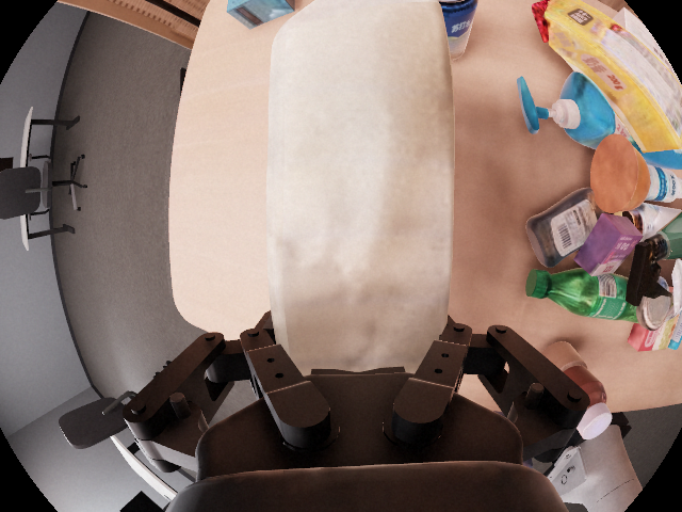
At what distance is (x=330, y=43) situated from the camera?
0.260ft

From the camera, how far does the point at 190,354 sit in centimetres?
8.3

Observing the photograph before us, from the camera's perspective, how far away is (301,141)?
9.0cm

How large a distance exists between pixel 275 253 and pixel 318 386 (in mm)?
52

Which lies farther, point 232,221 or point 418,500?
point 232,221

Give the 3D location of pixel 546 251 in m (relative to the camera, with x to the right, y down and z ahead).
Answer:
(0.218, -0.005, 0.221)

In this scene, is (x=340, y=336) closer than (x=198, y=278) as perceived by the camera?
Yes

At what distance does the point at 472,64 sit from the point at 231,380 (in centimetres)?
38.1

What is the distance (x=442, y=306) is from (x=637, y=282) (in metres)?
0.286

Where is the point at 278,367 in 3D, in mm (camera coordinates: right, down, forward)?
(-19, 33, 72)

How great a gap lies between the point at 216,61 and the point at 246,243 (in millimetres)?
328

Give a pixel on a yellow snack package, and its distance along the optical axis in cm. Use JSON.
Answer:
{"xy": [545, 41], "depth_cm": 15.3}

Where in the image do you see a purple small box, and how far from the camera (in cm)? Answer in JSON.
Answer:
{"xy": [605, 257], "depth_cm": 17.7}

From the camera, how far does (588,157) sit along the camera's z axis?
0.210 m

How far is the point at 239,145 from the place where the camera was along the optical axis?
1.142 ft

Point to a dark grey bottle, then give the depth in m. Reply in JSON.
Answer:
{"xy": [570, 226], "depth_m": 0.205}

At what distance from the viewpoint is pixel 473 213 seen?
277 millimetres

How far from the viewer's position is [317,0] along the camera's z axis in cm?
7.3

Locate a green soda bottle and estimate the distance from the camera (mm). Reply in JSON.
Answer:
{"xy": [598, 299], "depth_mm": 191}

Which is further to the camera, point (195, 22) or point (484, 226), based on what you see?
point (195, 22)

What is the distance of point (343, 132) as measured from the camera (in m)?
0.090
